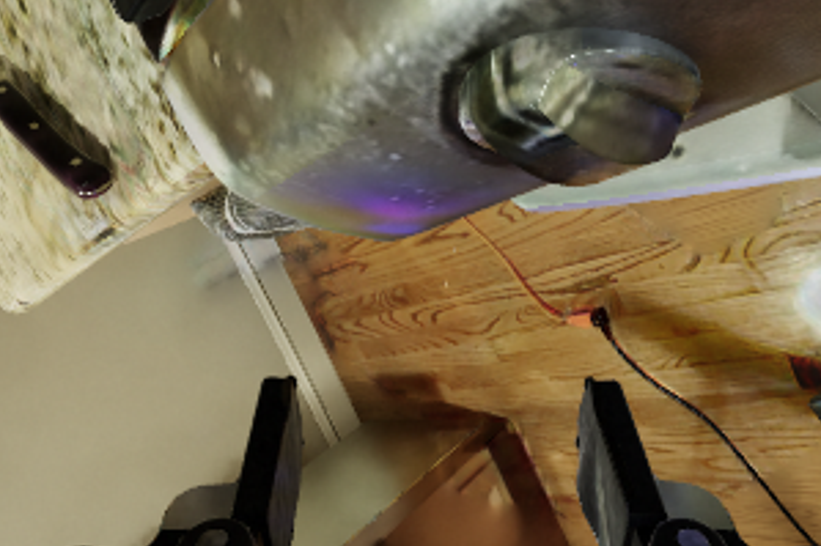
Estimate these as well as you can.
Question: does the tool need to go right to center on the paring knife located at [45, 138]
Write 1 for yes and 0 for no.
Answer: 0

Question: How far does the hand have to reach forward to get level with the paring knife? (in m)
Answer: Looks like 0.173 meters.

Question: in gripper-cam coordinates, is the burner knob an up move or a down move?
Answer: The answer is up.

